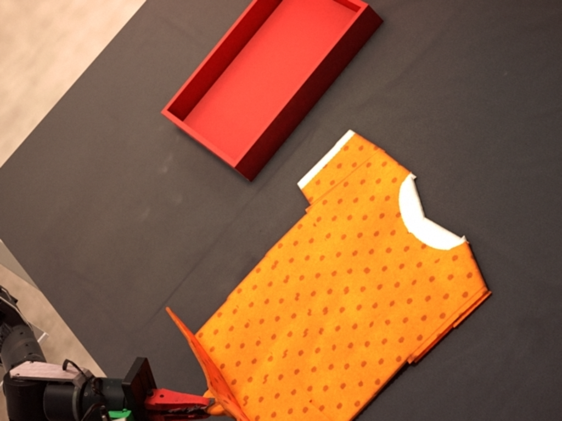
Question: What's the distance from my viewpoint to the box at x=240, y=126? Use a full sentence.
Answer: From the lens, the box at x=240, y=126 is about 2.12 metres away.

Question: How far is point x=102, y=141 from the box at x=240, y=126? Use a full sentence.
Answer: Taking depth into account, point x=102, y=141 and the box at x=240, y=126 are 0.30 metres apart.

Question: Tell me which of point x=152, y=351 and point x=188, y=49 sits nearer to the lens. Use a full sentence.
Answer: Of point x=188, y=49 and point x=152, y=351, the one nearer the lens is point x=152, y=351.

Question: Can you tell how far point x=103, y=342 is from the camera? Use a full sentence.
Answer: The z-distance from the camera to point x=103, y=342 is 2.06 metres.

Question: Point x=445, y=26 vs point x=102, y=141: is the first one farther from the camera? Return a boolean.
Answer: False

